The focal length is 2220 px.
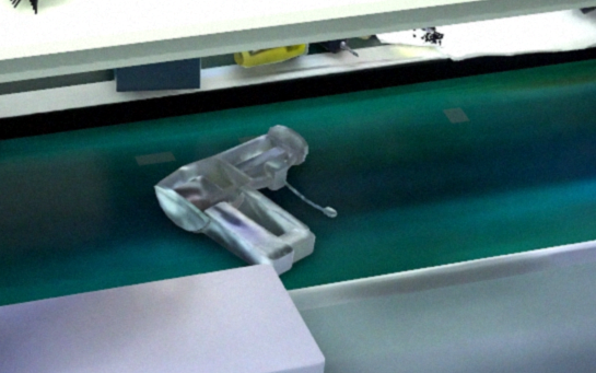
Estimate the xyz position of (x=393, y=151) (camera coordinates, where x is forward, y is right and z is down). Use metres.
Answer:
(3.024, 0.130, -0.048)

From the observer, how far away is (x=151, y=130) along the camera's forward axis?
118.78 inches

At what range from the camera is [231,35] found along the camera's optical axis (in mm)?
2371

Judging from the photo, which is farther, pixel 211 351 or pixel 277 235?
pixel 277 235

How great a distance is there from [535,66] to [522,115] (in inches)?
5.23

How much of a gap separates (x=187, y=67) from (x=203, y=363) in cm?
68.2

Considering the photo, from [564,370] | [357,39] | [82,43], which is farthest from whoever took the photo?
[357,39]

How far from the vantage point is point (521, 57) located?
10.530 ft

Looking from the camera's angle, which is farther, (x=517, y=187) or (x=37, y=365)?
(x=517, y=187)

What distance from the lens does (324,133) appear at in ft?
9.990

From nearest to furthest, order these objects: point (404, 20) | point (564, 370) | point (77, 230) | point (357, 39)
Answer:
point (404, 20) < point (564, 370) < point (77, 230) < point (357, 39)

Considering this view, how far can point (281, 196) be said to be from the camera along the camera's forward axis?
9.575ft

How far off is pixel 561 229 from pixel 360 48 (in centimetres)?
44.3

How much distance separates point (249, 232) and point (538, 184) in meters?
0.441

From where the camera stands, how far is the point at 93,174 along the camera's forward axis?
2923mm

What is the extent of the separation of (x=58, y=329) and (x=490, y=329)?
53.9cm

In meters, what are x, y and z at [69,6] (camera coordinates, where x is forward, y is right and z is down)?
(2.336, -0.241, -0.190)

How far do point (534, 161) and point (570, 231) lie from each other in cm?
16.0

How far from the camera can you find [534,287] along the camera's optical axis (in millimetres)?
2751

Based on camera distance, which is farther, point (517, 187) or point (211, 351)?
point (517, 187)

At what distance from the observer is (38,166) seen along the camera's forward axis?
2.927m

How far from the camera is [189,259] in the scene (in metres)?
2.792

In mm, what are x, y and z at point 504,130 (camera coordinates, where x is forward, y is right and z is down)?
(3088, 288, -78)
